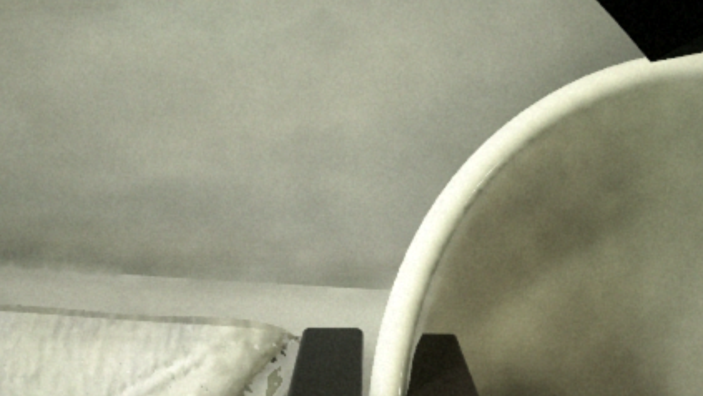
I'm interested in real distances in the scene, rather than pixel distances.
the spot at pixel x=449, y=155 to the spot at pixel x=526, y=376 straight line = 51 mm
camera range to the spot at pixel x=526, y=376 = 199 mm
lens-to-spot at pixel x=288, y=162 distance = 180 mm
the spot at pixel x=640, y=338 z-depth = 173 mm
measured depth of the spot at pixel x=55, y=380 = 159 mm
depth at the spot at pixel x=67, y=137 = 172 mm
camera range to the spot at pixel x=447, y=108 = 160 mm
